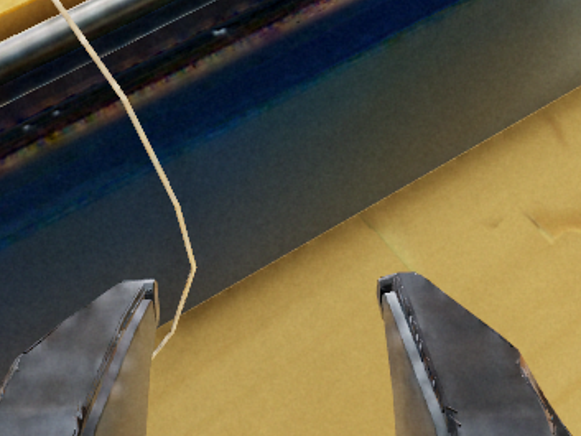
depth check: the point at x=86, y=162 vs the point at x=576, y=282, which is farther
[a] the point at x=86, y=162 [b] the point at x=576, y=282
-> b
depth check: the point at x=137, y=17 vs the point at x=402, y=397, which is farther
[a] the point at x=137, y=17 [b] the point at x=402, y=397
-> a
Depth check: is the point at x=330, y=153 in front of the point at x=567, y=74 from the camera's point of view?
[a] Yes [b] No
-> a
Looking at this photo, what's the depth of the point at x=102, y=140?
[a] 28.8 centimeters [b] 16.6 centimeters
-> b
